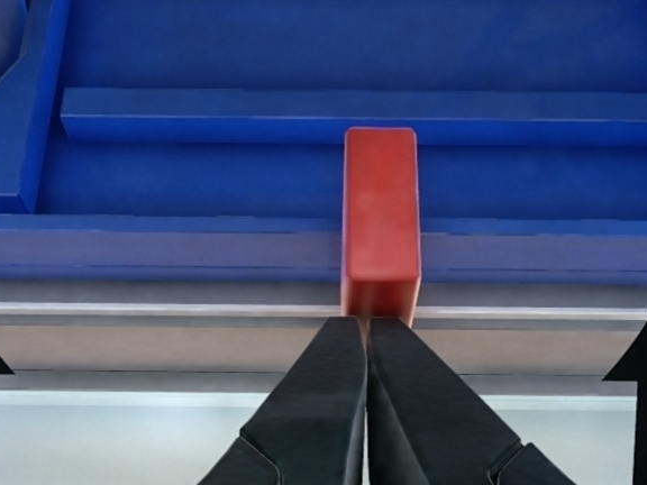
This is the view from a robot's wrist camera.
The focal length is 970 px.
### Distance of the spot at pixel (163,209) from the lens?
Approximately 16.3 centimeters

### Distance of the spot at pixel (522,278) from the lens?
Approximately 16.0 centimeters

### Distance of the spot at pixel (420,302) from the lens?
Approximately 16.1 centimeters

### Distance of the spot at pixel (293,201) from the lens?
Approximately 16.4 centimeters

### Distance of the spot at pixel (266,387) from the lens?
Approximately 18.0 centimeters

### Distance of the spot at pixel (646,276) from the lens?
Approximately 15.9 centimeters

